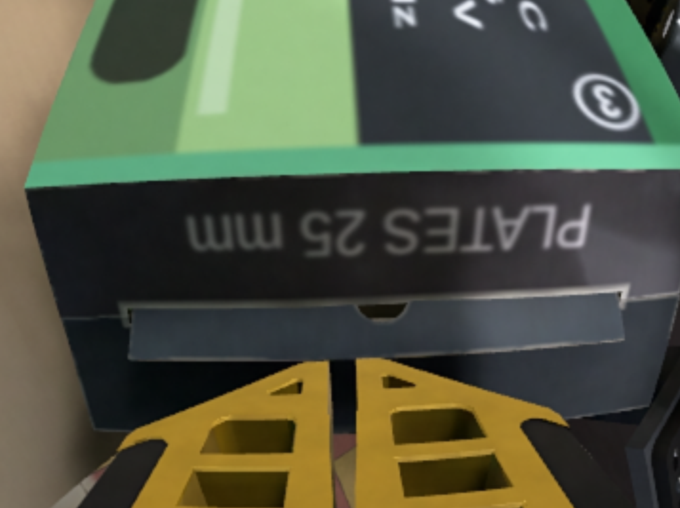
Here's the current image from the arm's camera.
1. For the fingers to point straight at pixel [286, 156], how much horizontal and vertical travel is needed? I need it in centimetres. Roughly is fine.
left 1, up 3
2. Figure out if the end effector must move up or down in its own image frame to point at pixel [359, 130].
up
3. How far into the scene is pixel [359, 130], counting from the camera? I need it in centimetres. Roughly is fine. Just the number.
10
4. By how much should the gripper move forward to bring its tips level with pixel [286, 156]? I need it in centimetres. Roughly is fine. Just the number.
2
